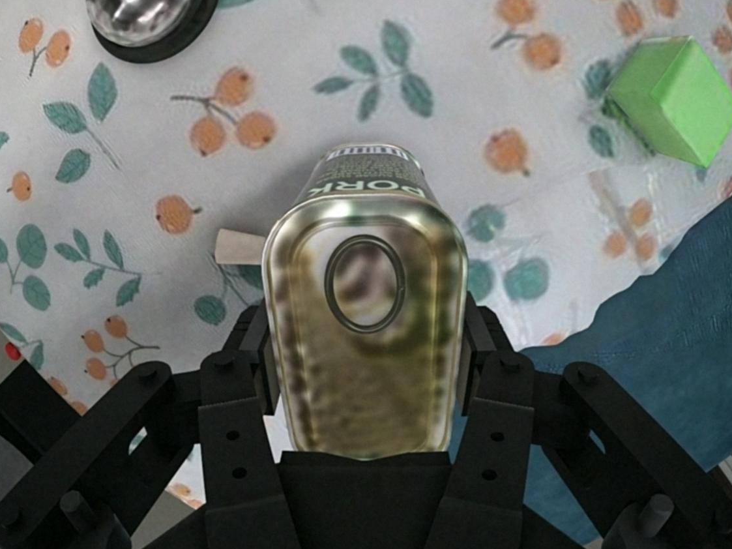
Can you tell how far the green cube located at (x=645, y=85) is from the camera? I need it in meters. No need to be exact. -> 0.17 m
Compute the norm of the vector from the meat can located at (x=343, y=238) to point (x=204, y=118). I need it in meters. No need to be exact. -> 0.16 m
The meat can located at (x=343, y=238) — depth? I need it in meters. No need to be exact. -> 0.10 m
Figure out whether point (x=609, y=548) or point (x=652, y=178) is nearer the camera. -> Point (x=609, y=548)
